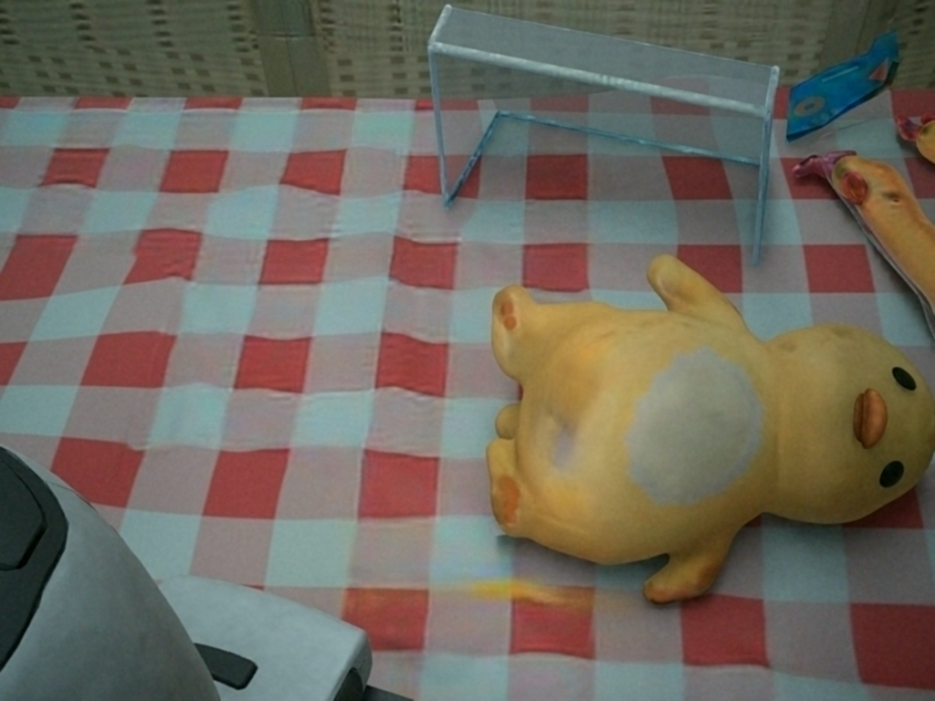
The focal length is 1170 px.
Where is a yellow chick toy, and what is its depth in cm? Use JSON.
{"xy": [686, 407], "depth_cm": 51.1}
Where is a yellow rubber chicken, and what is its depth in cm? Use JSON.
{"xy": [904, 202], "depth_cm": 68.7}
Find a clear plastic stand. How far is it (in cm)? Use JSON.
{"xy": [514, 59], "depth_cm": 65.0}
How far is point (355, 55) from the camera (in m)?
1.051
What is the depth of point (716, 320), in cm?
55.2
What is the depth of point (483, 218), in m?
0.748
